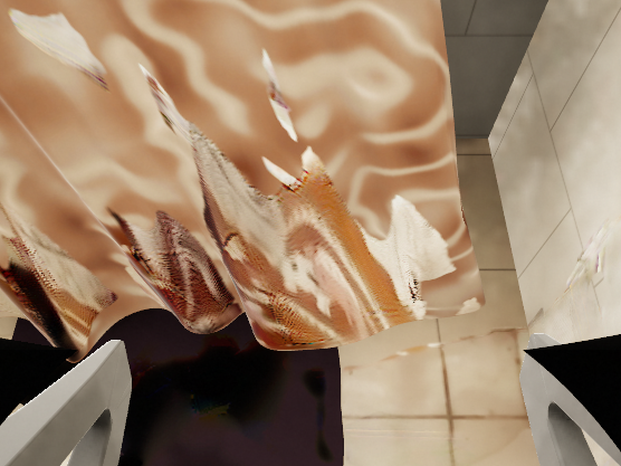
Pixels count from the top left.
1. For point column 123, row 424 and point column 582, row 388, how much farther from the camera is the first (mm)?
112 mm.
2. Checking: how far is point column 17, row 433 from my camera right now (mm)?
89 mm.
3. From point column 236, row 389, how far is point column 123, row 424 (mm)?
1021 mm.
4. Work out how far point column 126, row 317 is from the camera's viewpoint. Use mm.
1179 mm.
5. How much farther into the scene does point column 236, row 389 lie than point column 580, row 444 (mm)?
995 mm.
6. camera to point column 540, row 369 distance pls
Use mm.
123 mm.
